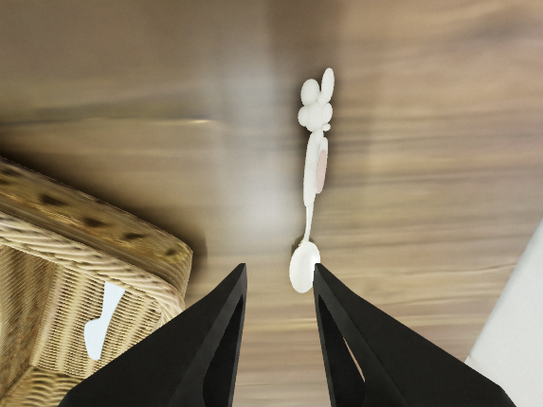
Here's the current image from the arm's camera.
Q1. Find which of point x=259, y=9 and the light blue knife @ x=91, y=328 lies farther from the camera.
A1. light blue knife @ x=91, y=328

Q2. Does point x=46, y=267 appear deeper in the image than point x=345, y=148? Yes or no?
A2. yes

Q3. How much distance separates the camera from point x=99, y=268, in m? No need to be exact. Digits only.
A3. 0.15

